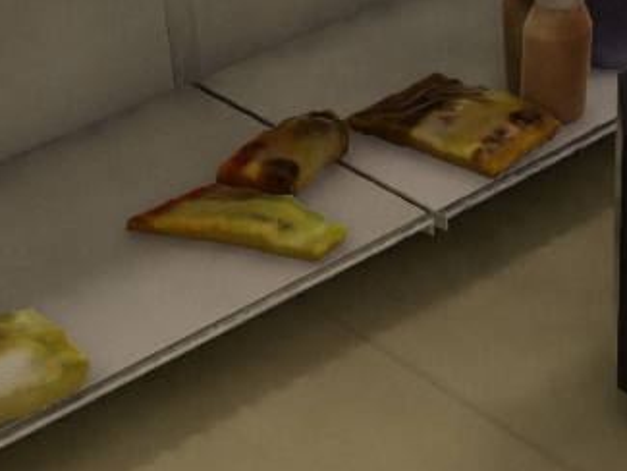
[request] When you look at this picture and think about how far things are from the camera, which would you say is nearer, the spot at pixel x=600, y=466 or the small drink bottle located at x=560, y=56?
[reply] spot at pixel x=600, y=466
[request] Estimate the distance from the camera to the yellow snack bag located at x=490, y=126. (Unit: feet) Roughly is fine. Number only.
[reply] 5
[request] nearer the camera? the spot at pixel x=288, y=441 or the spot at pixel x=126, y=45
[reply] spot at pixel x=288, y=441
[request] How far from the camera would you say the spot at pixel x=616, y=58 is? (Unit: feet) Roughly is fine. Number only.
[reply] 5
[request] Would you say the spot at pixel x=460, y=170 sits under 8 feet away from the camera?
[reply] Yes
[request] Please tell me the depth of the spot at pixel x=236, y=222 as seen from the camera. (Unit: feet) Roughly is fine. Number only.
[reply] 4
[request] What's the distance to the spot at pixel x=342, y=80 from the camera position? (Unit: feet) Roughly is fine. Number only.
[reply] 5
[request] What's the as-the-crow-flies distance from the spot at pixel x=288, y=441 to the yellow snack bag located at x=490, y=126? (Unit: feet) Roughly is fine. Number only.
[reply] 1
